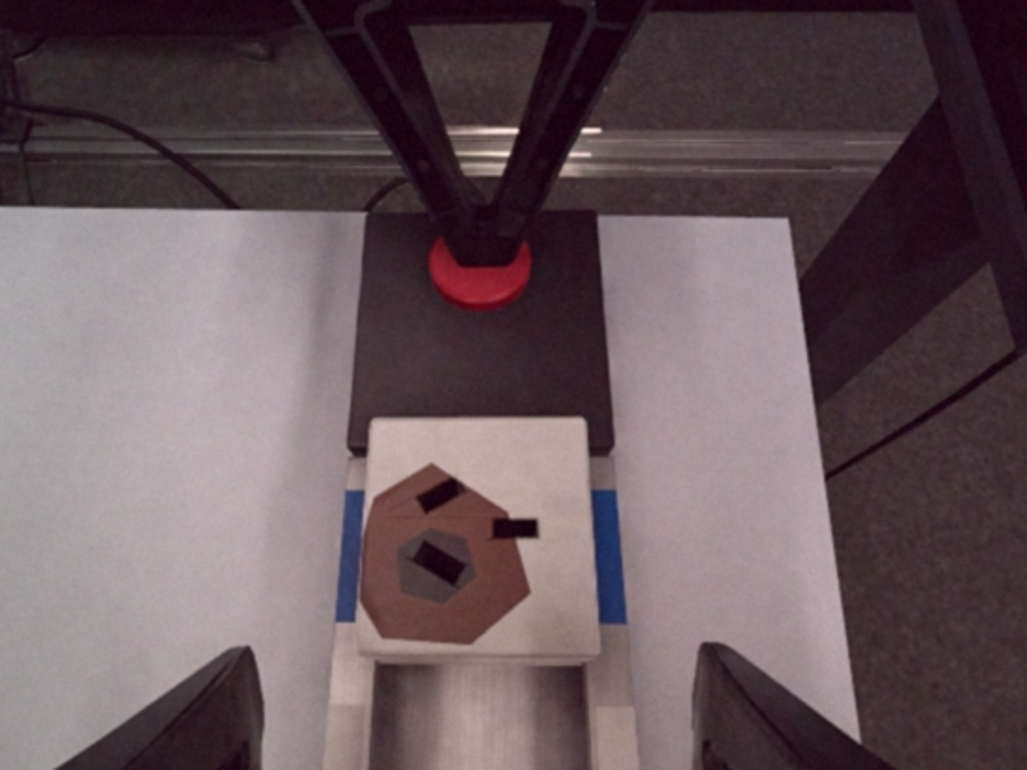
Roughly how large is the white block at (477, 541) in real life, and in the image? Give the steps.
Actual size ≈ 4.7 cm
Endpoints: (477, 418), (477, 665)
Apparent size = 665 - 418 = 247 px
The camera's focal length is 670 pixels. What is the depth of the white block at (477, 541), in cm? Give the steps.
Distance = focal length × actual size / apparent size = 670 × 4.7 / 247 = 12.7 cm
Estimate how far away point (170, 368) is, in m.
0.20
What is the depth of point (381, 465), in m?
0.13
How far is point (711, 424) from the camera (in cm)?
18.9
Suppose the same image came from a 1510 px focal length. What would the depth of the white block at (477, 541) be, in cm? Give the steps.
Distance = focal length × actual size / apparent size = 1510 × 4.7 / 247 = 28.7 cm
